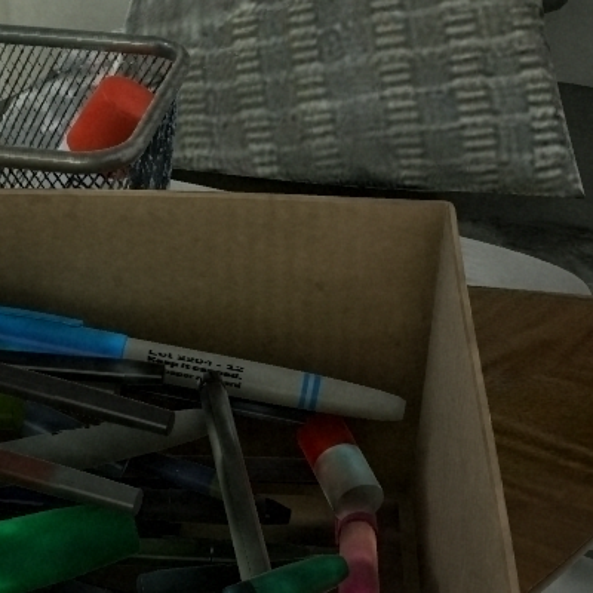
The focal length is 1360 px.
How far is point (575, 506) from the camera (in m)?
0.44
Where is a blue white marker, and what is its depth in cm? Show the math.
Pixel: (307, 396)
Edges: (123, 355), (404, 410)
Size in pixels = sqrt((404 - 123)**2 + (410 - 355)**2) = 286 px
Physical size ~ 8.3 cm
Depth = focal length * physical size / size in pixels = 1360 * 8.3 / 286 = 39.5 cm
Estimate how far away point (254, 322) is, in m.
0.41
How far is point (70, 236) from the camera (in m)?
0.40
